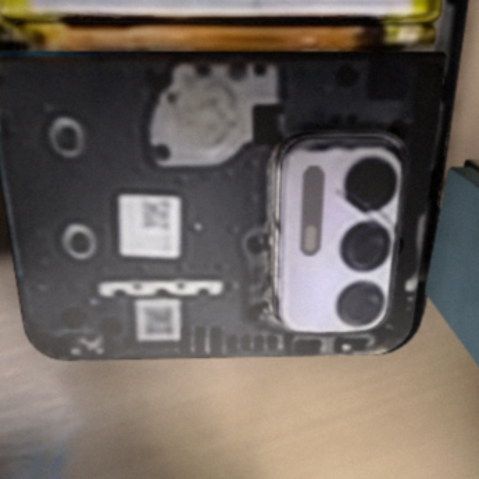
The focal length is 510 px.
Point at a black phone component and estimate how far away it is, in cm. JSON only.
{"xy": [326, 189], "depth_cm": 7.8}
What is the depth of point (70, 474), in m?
0.11
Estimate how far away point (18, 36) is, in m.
0.07
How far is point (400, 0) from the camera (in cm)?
7.3
